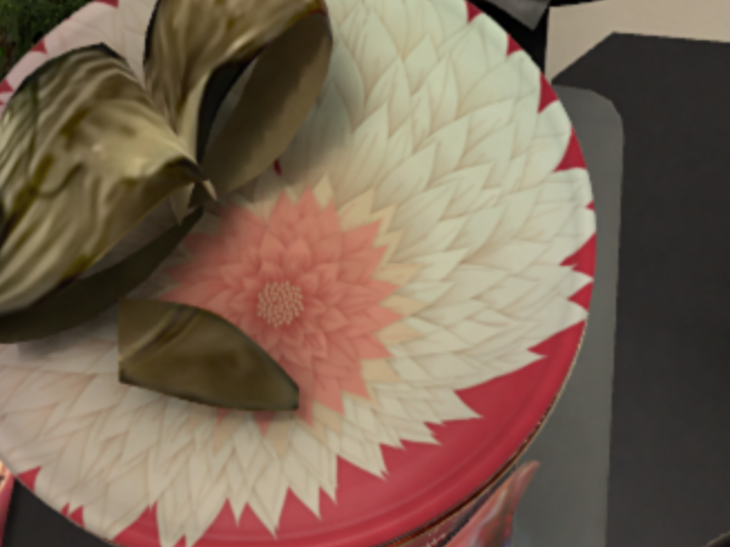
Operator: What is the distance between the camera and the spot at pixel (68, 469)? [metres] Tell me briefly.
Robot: Depth: 0.225m.
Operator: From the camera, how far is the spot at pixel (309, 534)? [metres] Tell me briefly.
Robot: It's 0.217m away.
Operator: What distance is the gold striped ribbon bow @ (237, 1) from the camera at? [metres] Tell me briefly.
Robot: Roughly 0.216m from the viewpoint.
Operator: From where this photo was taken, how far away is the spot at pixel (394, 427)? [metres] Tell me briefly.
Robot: Maybe 0.224m.
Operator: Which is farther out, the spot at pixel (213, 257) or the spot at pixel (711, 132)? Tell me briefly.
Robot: The spot at pixel (711, 132) lies farther out.
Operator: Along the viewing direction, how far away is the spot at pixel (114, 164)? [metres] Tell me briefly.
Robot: Close to 0.210m.
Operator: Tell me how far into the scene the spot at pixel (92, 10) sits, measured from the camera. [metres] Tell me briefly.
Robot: Roughly 0.266m.
